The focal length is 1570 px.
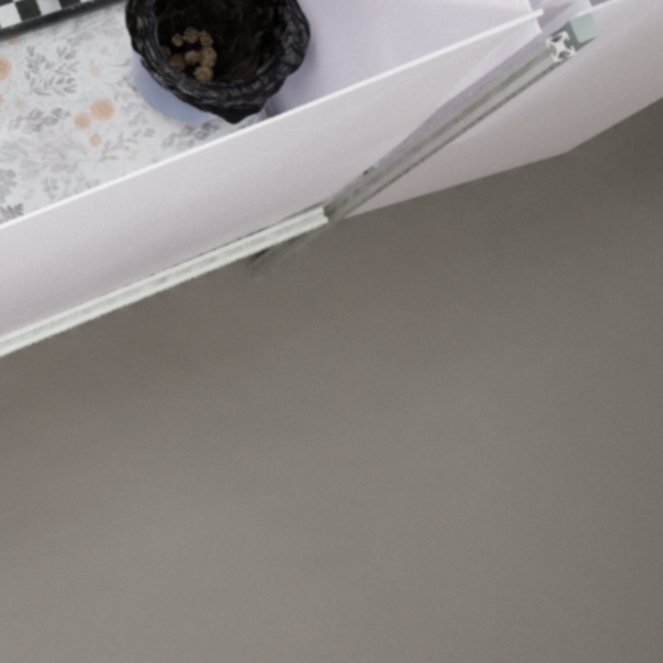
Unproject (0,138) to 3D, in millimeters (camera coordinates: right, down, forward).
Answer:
(-546, -319, 2569)

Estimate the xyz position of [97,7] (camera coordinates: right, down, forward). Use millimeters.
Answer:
(-393, -545, 2618)

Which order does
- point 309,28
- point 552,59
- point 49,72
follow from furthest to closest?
point 49,72 → point 309,28 → point 552,59

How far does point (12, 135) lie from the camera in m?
2.58

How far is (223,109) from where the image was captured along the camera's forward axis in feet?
8.00

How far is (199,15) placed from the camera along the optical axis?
2607 mm

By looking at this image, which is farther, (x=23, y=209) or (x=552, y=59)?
(x=23, y=209)

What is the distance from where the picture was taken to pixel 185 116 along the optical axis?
8.488 feet

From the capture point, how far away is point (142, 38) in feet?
7.74

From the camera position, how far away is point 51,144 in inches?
101.99

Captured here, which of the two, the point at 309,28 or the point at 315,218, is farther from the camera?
the point at 315,218

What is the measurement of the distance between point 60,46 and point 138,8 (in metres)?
0.30

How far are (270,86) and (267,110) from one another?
0.33 meters

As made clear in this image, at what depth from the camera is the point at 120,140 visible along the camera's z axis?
2.62 m

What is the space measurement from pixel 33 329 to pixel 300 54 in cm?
64.0

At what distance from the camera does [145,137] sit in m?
2.63

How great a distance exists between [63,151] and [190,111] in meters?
0.23
